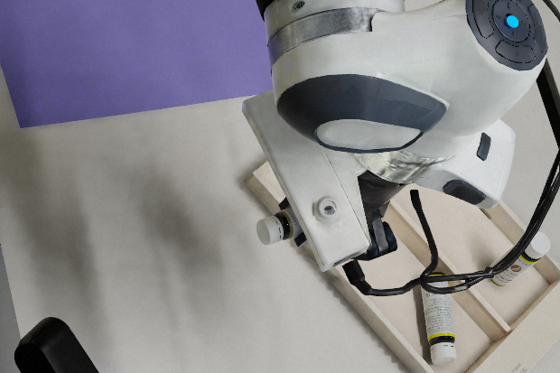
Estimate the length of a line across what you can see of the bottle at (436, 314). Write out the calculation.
Actual size ~ 2.4 cm
Edge pixels: (424, 316), (452, 313)
Apparent size = sqrt((452 - 424)**2 + (316 - 313)**2) = 28 px
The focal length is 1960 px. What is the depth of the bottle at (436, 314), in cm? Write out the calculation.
Depth = focal length * actual size / apparent size = 1960 * 2.4 / 28 = 168.0 cm
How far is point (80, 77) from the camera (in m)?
1.684
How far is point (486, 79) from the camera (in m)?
1.282
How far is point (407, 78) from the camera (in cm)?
127.6
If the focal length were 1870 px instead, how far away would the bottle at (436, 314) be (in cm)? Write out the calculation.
Depth = focal length * actual size / apparent size = 1870 * 2.4 / 28 = 160.3 cm
